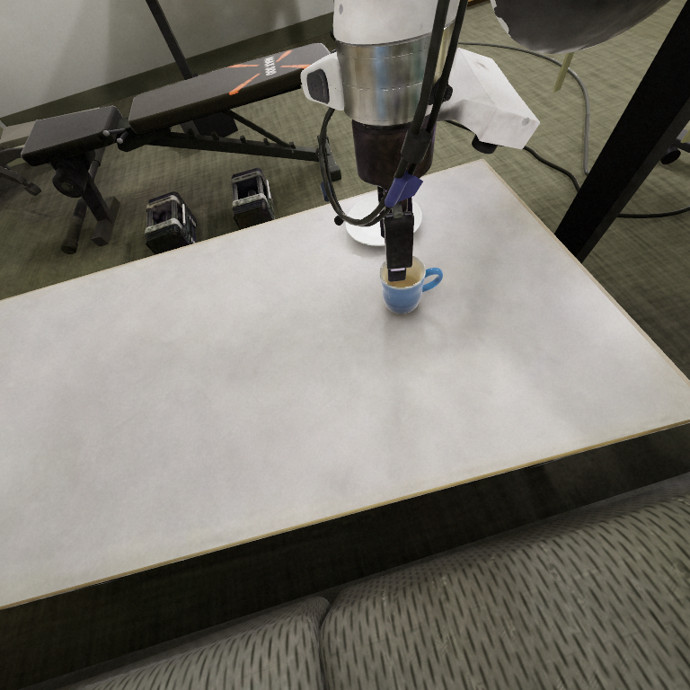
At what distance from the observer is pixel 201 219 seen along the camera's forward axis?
142.3cm

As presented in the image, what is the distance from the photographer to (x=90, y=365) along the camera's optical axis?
1.630ft

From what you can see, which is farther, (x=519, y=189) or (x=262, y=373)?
(x=519, y=189)

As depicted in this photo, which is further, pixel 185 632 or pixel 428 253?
pixel 185 632

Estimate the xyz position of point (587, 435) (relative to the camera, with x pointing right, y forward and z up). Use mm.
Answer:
(274, 331, -102)

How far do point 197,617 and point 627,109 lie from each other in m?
1.34

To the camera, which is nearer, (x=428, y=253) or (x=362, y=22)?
(x=362, y=22)

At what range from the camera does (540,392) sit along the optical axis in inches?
14.26

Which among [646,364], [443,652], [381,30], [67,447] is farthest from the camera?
[67,447]

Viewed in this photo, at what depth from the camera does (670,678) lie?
0.24 metres

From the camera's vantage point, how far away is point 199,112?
112.7 centimetres

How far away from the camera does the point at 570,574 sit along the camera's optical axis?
0.954 ft

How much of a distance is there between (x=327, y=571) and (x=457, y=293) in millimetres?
670

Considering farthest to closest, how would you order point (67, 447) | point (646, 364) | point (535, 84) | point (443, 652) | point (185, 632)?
point (535, 84) → point (185, 632) → point (67, 447) → point (646, 364) → point (443, 652)

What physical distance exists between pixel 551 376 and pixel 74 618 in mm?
1143

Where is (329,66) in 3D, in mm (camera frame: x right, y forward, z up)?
(-13, 233, 221)

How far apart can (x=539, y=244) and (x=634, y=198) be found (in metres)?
1.02

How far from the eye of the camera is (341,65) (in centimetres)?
21.9

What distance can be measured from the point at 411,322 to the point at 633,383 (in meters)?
0.27

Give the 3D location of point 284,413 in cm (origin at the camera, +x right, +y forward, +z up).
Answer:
(-8.3, 40.0, -9.4)

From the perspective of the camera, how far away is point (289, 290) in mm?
510

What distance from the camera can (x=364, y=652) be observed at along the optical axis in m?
0.29

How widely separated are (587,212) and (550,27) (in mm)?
712
